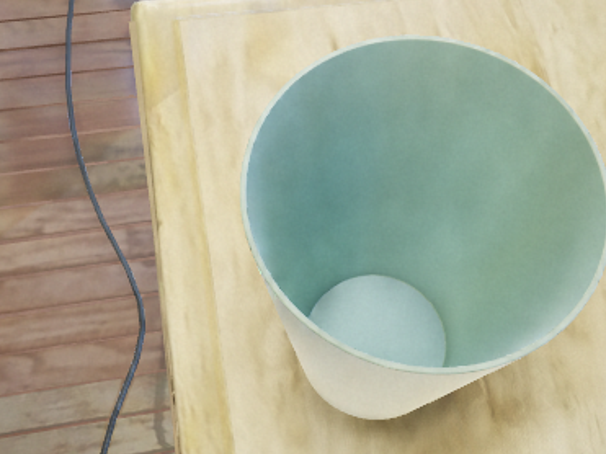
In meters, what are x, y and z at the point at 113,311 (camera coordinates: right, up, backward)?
(-0.270, -0.121, -1.273)

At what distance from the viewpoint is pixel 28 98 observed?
141.4 centimetres

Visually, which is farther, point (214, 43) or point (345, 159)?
point (214, 43)

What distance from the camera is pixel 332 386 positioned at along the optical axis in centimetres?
25.4

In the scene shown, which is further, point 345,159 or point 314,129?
point 345,159

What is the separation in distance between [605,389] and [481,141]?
12.6 cm

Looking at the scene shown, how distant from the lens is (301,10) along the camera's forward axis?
38.1 cm

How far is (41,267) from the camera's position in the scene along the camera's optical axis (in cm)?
129.8

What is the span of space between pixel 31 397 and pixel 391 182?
1.055m

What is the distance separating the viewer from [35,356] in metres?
1.244

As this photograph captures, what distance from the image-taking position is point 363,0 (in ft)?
1.272

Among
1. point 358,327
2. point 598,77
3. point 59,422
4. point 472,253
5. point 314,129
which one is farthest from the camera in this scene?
point 59,422

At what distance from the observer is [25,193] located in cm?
134.6

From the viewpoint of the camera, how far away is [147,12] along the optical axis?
0.383m

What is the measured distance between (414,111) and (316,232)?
5.8 cm

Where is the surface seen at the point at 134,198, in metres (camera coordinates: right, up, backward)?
(-0.255, 0.044, -1.347)

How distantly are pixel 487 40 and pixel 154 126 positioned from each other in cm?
14.9
